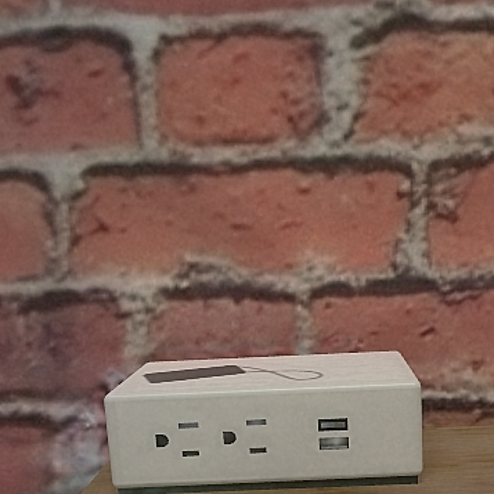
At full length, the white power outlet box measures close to 0.14 meters.
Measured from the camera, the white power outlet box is 0.28 meters away.
